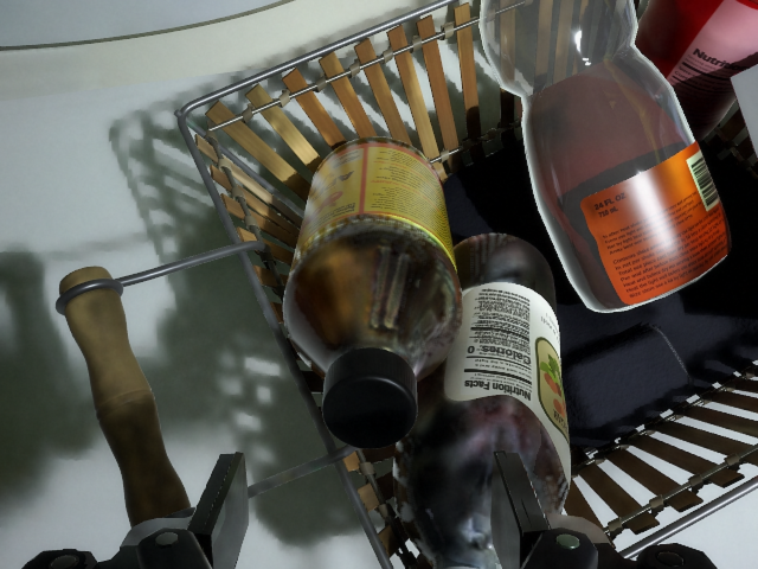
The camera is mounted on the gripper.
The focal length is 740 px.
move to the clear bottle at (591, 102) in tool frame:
9.8 cm to the right, 9.3 cm up and 16.3 cm forward
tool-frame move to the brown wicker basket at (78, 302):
10.3 cm to the left, 2.7 cm up and 7.1 cm forward
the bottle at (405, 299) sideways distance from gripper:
1.2 cm to the right
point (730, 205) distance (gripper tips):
28.4 cm
